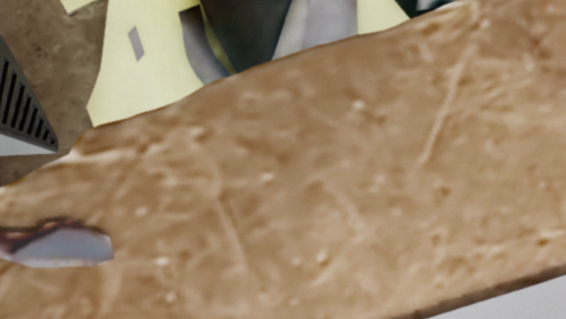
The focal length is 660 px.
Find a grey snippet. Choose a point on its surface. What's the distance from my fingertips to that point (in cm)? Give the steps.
Where the fingertips would meet: at (21, 240), depth ≈ 20.5 cm
Grey snippet: at (135, 39), depth ≈ 94.1 cm
Ahead = object depth − fingertip depth = 94.1 − 20.5 = 73.6 cm
Right of the fingertips ≈ -9.4 cm
Down from the fingertips ≈ -22.1 cm
Distance = √(ahead² + right² + down²) = √(73.6² + (-9.4)² + (-22.1)²) = 77.4 cm
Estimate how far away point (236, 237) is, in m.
0.264
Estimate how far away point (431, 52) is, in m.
0.270
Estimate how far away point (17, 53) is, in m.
1.019
